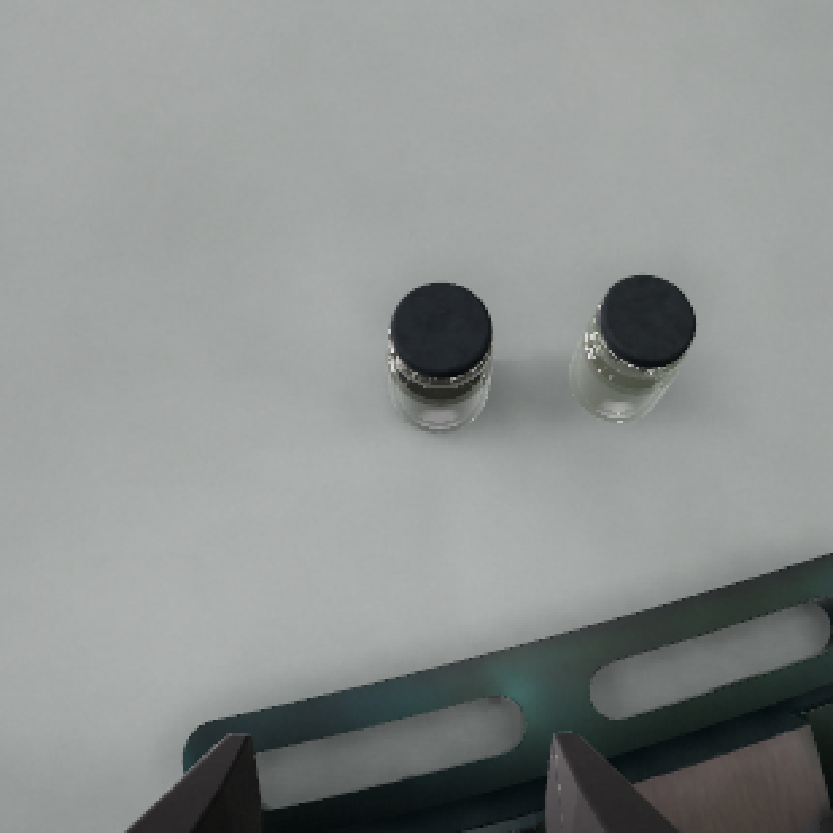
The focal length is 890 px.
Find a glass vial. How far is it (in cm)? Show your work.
Pixel: (427, 394)
Edge pixels: (388, 376), (487, 386)
Size in pixels = sqrt((487 - 388)^2 + (386 - 376)^2) = 100 px
Actual size: about 1.9 cm
Distance = focal length * actual size / size in pixels = 890 * 1.9 / 100 = 16.9 cm
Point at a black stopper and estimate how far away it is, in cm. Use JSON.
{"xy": [648, 311], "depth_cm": 16.2}
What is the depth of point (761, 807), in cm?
14.8
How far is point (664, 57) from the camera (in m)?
0.217
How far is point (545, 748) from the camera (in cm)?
16.8
